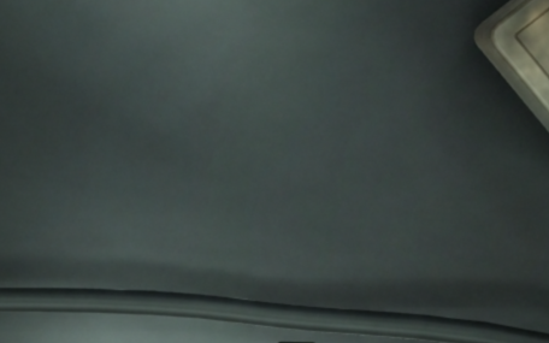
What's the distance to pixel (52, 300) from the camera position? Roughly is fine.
24 centimeters from the camera.
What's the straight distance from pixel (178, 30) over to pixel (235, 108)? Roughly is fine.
Straight line: 3 centimeters.
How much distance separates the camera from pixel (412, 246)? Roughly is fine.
Pixel (412, 246) sits about 25 centimeters away.
